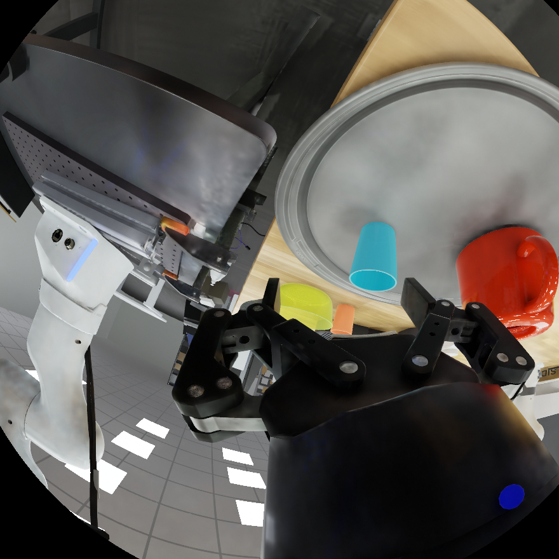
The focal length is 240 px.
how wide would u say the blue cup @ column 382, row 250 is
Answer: 3.6 cm
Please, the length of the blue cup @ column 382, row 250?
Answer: 6.4 cm
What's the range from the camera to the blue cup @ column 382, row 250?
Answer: 19.0 cm
